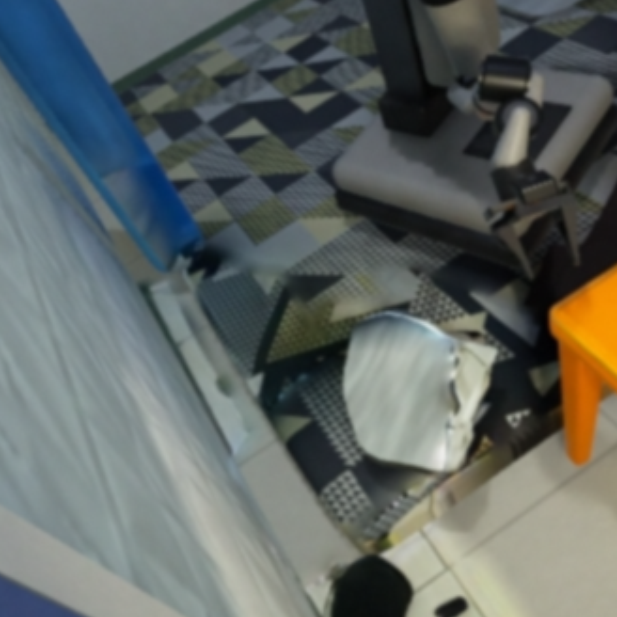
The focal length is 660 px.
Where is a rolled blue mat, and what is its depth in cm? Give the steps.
Pixel: (98, 136)
Edges: (58, 137), (116, 94)
Span in the image = sqrt((116 - 58)**2 + (137 - 94)**2) = 72 px
True span ~ 15.9 cm
Distance from the camera = focal length * true span / span in the image = 660 * 15.9 / 72 = 145.8 cm
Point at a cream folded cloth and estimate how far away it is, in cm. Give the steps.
Pixel: (424, 369)
Edges: (394, 460), (428, 323)
Span in the image = sqrt((428 - 394)**2 + (460 - 323)**2) = 141 px
True span ~ 26.0 cm
Distance from the camera = focal length * true span / span in the image = 660 * 26.0 / 141 = 121.7 cm
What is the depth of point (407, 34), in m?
1.350
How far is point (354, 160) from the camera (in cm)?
153.5
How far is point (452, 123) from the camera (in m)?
1.503
